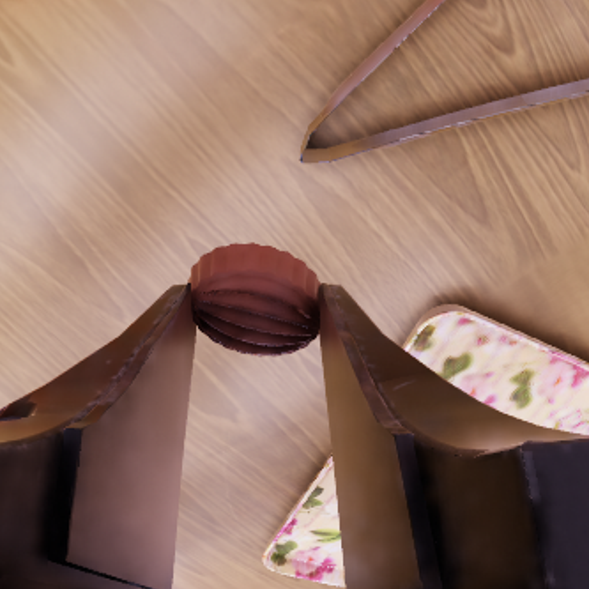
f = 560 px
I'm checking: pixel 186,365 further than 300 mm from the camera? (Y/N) N.
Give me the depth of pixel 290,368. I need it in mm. 366
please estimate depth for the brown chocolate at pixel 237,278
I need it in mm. 135
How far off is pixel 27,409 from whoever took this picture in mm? 75
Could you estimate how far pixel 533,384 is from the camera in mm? 368
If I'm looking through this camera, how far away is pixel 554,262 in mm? 327
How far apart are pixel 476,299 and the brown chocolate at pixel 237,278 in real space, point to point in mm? 242
